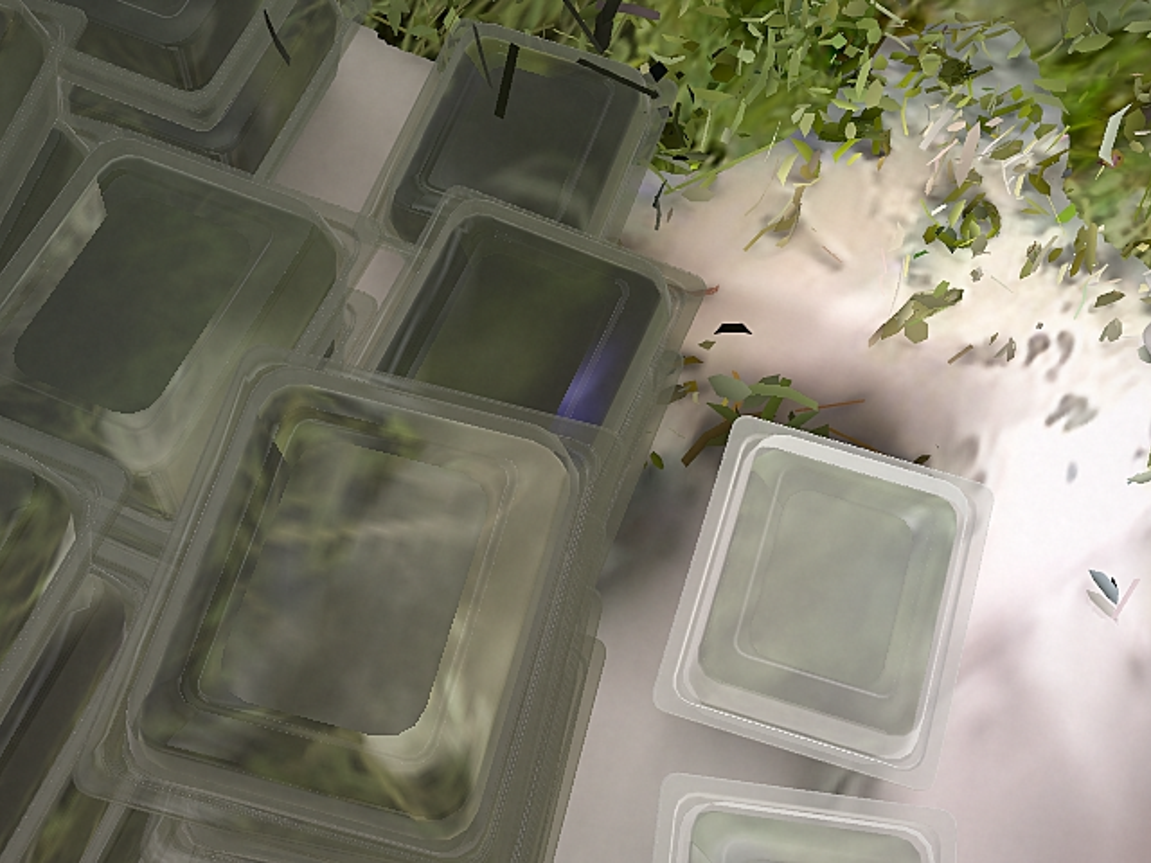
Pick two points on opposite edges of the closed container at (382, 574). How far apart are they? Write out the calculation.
Physical span ≈ 12.9 cm
Edge pixels: (282, 849), (412, 379)
Span in the image = √((412 − 282)² + (849 − 379)²) = 488 px
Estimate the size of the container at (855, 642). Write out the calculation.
Physical span ≈ 12.2 cm
Edge pixels: (789, 751), (878, 453)
Span in the image = √((878 − 789)² + (751 − 453)²) = 311 px
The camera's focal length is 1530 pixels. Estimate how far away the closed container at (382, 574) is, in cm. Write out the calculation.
Distance from the camera = focal length × physical span / span in the image = 1530 × 12.9 / 488 = 40.4 cm
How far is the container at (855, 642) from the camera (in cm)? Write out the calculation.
Distance from the camera = focal length × physical span / span in the image = 1530 × 12.2 / 311 = 60.0 cm
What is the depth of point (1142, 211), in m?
0.724
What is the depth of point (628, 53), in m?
0.712
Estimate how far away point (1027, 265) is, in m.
0.717
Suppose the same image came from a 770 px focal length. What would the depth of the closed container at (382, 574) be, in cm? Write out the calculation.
Distance from the camera = focal length × physical span / span in the image = 770 × 12.9 / 488 = 20.4 cm
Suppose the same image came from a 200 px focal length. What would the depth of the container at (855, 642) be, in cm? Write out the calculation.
Distance from the camera = focal length × physical span / span in the image = 200 × 12.2 / 311 = 7.8 cm
